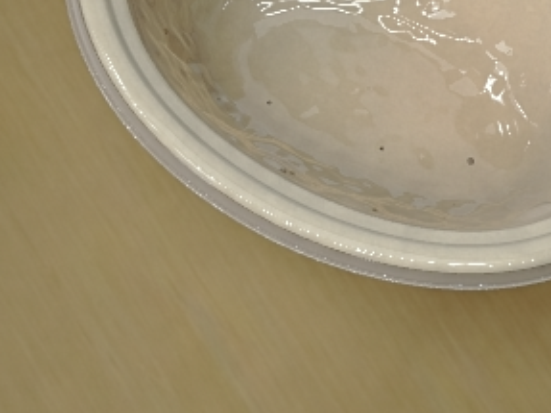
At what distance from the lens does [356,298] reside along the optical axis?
0.991 meters

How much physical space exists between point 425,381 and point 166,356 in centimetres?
8.8

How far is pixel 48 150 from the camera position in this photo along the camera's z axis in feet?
3.313

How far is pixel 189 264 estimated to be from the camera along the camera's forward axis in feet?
3.263

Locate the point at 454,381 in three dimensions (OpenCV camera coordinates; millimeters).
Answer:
(61, 59, 980)

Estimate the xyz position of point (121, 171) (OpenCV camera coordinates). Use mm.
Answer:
(-53, -12, 1007)

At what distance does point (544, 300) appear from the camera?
993 mm

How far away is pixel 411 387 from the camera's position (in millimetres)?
979

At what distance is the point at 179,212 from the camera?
3.287 feet

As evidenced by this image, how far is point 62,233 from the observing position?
998 mm

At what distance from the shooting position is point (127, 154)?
1010mm

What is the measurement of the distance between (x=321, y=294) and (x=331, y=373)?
0.029 meters
